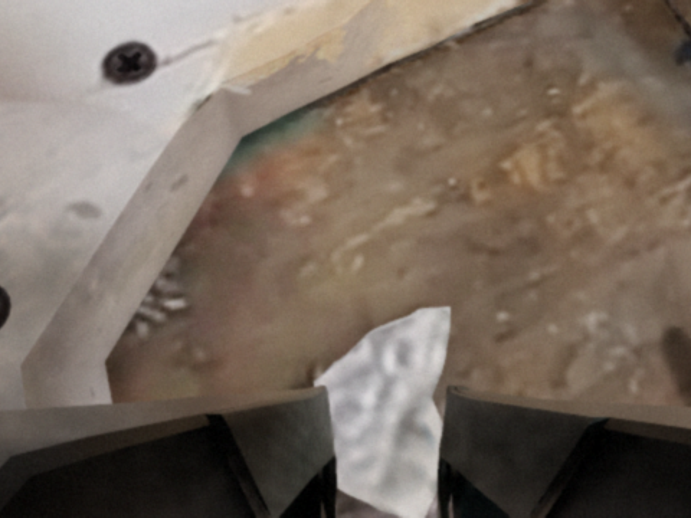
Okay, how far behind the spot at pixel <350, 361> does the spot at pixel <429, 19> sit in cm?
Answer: 3.2 cm
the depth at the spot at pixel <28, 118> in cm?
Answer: 9.6 cm
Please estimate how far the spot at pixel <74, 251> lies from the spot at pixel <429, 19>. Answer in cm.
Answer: 8.1 cm
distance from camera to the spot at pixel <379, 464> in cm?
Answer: 9.0 cm
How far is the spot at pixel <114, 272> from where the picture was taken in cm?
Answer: 9.8 cm
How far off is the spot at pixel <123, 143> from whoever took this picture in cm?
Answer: 9.4 cm
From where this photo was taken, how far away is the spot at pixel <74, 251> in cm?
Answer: 8.8 cm
